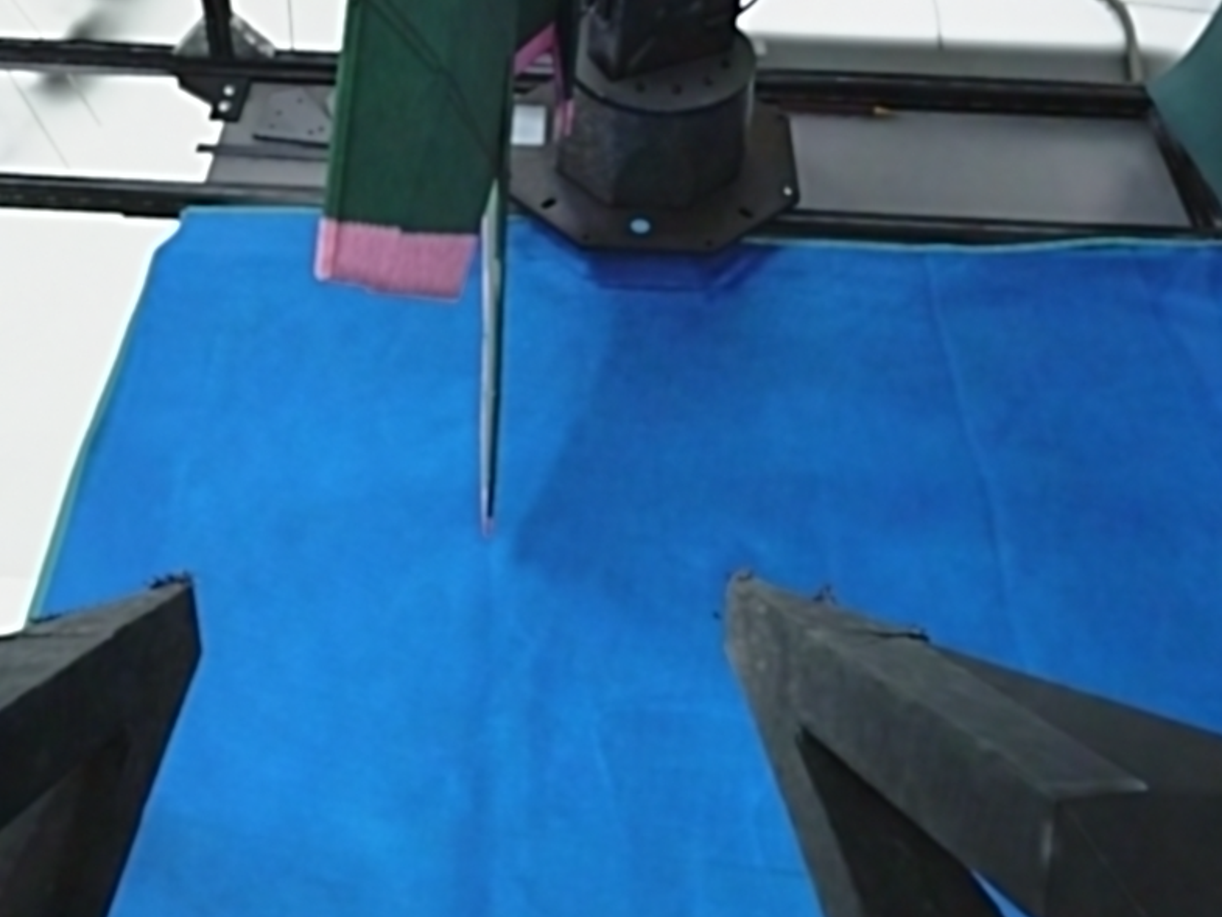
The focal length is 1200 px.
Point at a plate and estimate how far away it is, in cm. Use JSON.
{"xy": [310, 128], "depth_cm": 91.0}
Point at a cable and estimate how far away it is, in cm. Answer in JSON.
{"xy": [1135, 63], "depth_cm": 97.7}
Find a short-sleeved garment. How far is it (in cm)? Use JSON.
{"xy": [439, 97], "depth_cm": 30.6}
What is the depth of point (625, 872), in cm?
57.3
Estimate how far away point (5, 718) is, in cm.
10.4
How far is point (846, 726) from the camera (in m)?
0.120
